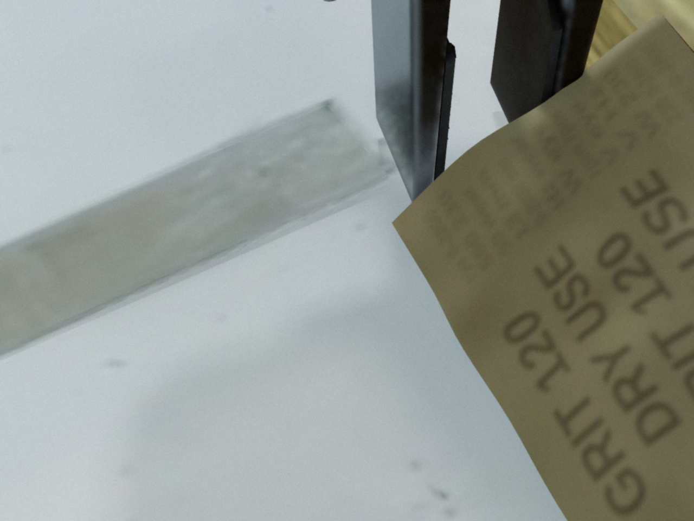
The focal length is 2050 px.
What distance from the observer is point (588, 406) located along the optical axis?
365 millimetres

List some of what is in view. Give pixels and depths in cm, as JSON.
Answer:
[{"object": "flat grey strip", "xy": [261, 190], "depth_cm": 43.5}]

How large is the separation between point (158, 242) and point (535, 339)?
0.293ft

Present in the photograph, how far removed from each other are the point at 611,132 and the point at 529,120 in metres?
0.022

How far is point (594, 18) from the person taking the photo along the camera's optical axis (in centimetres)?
39.5

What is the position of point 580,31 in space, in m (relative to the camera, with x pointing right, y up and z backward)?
(0.045, 0.044, -0.397)

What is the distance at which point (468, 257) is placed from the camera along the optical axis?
40.1cm

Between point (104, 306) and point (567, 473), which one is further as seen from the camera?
point (104, 306)

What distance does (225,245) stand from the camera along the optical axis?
1.393ft

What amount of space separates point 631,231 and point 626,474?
0.161 ft

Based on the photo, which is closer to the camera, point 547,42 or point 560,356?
point 560,356

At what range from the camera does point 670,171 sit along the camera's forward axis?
384mm

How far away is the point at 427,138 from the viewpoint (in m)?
0.411

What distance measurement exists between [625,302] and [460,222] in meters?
0.047

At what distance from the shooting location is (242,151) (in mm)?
444

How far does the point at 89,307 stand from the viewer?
41.5 cm

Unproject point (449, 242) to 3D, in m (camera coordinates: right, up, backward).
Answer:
(0.020, 0.003, -0.406)

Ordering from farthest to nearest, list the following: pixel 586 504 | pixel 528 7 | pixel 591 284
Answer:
pixel 528 7
pixel 591 284
pixel 586 504
